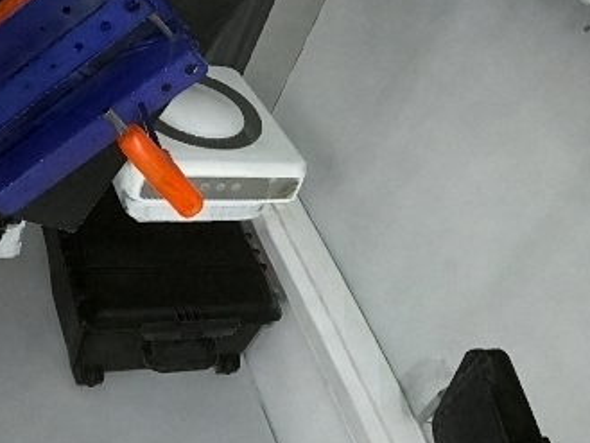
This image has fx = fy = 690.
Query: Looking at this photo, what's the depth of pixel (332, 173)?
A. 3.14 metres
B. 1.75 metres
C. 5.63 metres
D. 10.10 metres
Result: B
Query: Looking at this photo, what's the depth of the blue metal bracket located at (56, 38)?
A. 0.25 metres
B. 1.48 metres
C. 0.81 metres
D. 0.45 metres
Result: D
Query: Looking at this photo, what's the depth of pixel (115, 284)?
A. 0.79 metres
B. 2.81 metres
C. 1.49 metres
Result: C
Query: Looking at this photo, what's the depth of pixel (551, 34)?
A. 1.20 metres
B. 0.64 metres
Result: A
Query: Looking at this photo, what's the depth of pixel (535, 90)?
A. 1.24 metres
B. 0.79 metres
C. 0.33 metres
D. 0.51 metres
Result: A
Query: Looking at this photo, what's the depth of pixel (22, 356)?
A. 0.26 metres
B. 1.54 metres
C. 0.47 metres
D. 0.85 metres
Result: B
